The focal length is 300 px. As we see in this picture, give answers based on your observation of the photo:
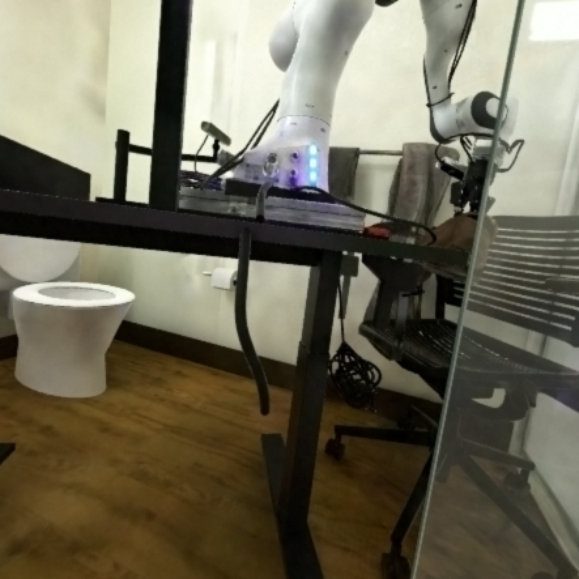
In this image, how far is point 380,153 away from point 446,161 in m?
0.37

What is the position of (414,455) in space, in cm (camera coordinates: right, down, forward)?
(46.5, 60.2, 113.7)

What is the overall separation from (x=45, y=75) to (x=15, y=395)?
1.45m

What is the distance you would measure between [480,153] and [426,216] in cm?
35.8

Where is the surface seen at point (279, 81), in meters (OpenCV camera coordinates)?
(-0.046, -0.974, 1.315)

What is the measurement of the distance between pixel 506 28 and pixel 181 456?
1886 millimetres

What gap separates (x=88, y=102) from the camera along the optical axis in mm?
1561

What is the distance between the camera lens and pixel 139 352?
170.9cm

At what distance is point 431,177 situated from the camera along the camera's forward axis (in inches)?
42.76

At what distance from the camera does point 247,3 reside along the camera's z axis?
51.65 inches

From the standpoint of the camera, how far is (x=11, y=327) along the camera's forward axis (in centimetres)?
146.3

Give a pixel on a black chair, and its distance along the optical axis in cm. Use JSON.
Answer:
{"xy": [399, 566], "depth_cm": 69.1}

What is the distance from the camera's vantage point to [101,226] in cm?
52.2

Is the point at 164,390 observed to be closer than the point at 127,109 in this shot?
Yes

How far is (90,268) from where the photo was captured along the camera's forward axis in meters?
1.78

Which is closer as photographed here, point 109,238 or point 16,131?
point 109,238

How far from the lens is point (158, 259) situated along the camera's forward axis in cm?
166.7

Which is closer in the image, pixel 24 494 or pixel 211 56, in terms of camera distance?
pixel 24 494
